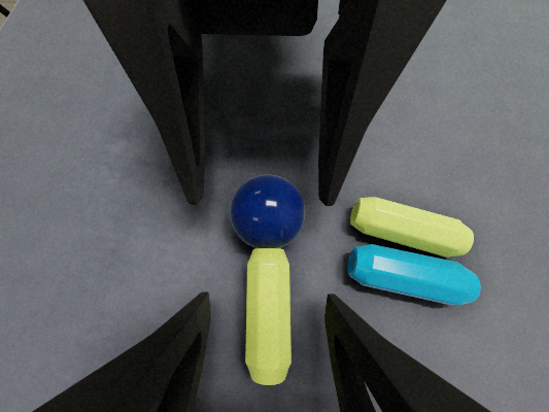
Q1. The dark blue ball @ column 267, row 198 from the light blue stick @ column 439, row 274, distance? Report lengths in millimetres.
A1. Best guess: 78 mm.

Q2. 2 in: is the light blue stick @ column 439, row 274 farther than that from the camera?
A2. yes

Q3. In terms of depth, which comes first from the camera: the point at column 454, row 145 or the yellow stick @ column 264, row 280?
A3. The yellow stick @ column 264, row 280 is closer.

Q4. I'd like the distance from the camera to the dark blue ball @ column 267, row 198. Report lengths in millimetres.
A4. The dark blue ball @ column 267, row 198 sits about 101 mm away.

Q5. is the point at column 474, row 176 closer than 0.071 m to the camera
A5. no

